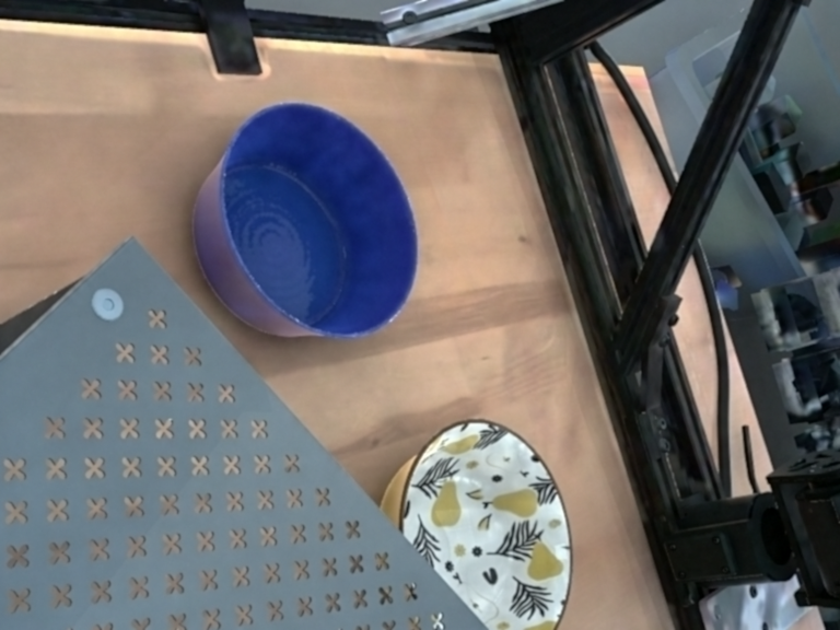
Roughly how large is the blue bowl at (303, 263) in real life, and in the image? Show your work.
Real span ~ 11.6 cm
Edge pixels: (192, 220), (414, 220)
Apparent span = 414 - 192 = 222 px
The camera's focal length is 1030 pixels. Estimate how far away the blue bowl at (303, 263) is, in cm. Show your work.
Depth = focal length * real span / apparent span = 1030 * 11.6 / 222 = 53.8 cm
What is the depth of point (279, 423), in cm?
33.4
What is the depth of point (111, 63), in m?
0.489
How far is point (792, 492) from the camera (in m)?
0.637
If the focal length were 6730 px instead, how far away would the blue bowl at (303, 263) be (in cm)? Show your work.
Depth = focal length * real span / apparent span = 6730 * 11.6 / 222 = 351.7 cm
